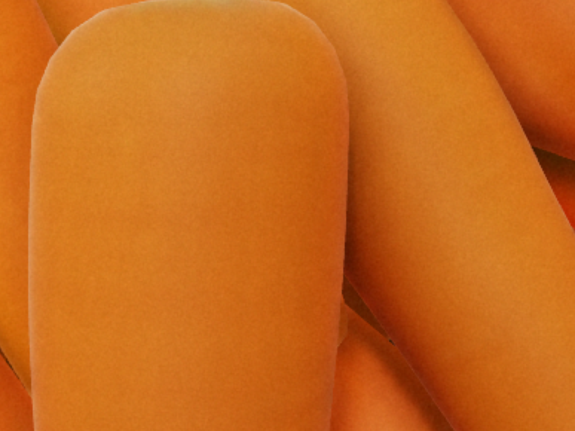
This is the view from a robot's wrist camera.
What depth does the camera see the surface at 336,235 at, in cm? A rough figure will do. 15 cm.
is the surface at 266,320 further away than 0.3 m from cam No.
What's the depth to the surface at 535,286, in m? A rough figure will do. 0.17 m.
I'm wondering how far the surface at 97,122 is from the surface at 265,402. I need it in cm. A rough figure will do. 4 cm.
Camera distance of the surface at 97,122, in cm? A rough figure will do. 14 cm.
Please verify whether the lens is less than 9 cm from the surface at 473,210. No.
